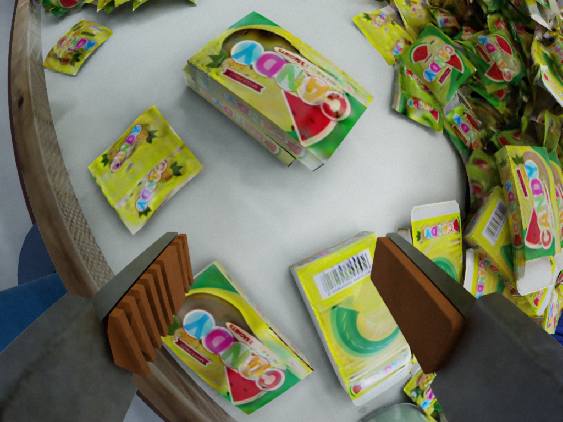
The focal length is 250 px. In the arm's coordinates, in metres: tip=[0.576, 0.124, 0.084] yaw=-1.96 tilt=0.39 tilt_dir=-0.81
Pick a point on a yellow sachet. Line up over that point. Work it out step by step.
Yellow sachet: pixel (128, 162)
Going straight down, the gripper lands at: (257, 240)
Gap right in the image ~ -0.083 m
Gap up in the image ~ 0.047 m
Image right, in the arm's axes = (cos(yaw), sin(yaw)) = (cos(-1.96), sin(-1.96)) = (-0.379, -0.925)
Image up, in the arm's axes = (-sin(yaw), cos(yaw)) = (0.925, -0.379)
Move = gap right * image right + gap up * image up = -0.083 * (-0.379, -0.925) + 0.047 * (0.925, -0.379) = (0.075, 0.059) m
Goal = tip + move = (0.576, 0.124) + (0.075, 0.059) = (0.651, 0.183) m
Length of the move = sqrt(0.075**2 + 0.059**2) = 0.095 m
Already lined up (within 0.02 m)? 0.095 >= 0.02, so no
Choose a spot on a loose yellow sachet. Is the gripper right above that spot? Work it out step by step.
Loose yellow sachet: pixel (79, 49)
Going straight down, the gripper lands at: (257, 240)
Gap right in the image ~ -0.156 m
Gap up in the image ~ 0.149 m
Image right, in the arm's axes = (cos(yaw), sin(yaw)) = (cos(-1.96), sin(-1.96)) = (-0.379, -0.925)
Image up, in the arm's axes = (-sin(yaw), cos(yaw)) = (0.925, -0.379)
Move = gap right * image right + gap up * image up = -0.156 * (-0.379, -0.925) + 0.149 * (0.925, -0.379) = (0.197, 0.088) m
Goal = tip + move = (0.576, 0.124) + (0.197, 0.088) = (0.773, 0.212) m
Length of the move = sqrt(0.197**2 + 0.088**2) = 0.216 m
Lined up (within 0.02 m)? 0.216 >= 0.02, so no
